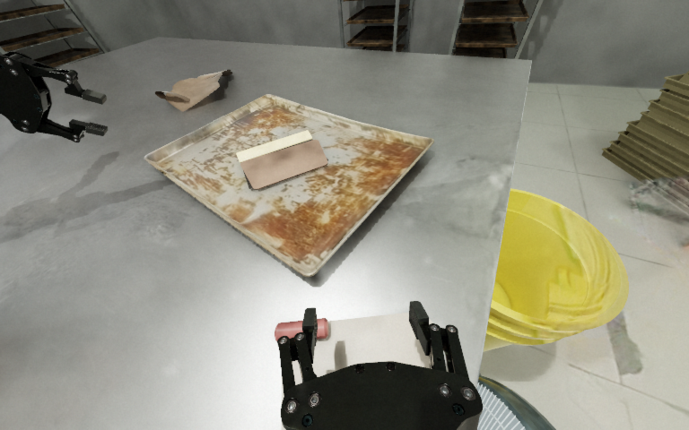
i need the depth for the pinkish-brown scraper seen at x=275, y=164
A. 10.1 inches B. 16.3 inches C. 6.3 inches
B.
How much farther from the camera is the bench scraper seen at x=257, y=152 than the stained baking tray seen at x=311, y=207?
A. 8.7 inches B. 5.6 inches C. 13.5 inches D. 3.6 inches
D.
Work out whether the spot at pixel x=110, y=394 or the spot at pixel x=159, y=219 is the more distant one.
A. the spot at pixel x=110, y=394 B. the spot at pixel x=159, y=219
B.
